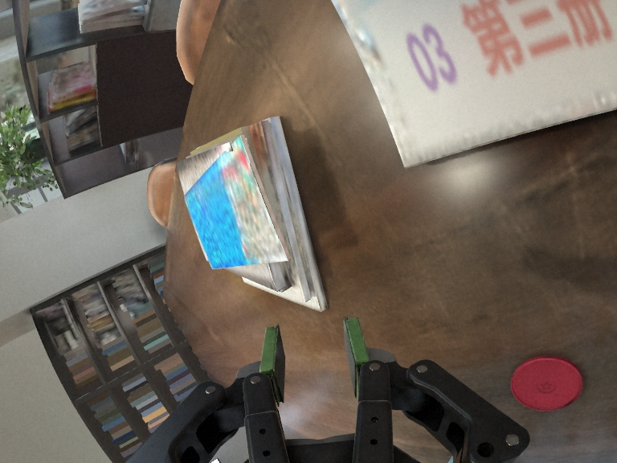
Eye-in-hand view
Camera distance of the book at column 275, row 198 (cm)? -> 38.2 centimeters
Is the blue magazine at column 226, row 197 further back in the scene than the point at column 447, row 47? -> yes
How far off is the red round coaster at column 556, row 391 from whoever took this picture (cm)? -> 20.2 centimeters
How far does the point at column 276, row 391 lie from the point of view of this shot (cm)? -> 11.7 centimeters
Between the blue magazine at column 226, row 197 and the red round coaster at column 556, row 391, how far is it (cm)? -> 47.7 centimeters
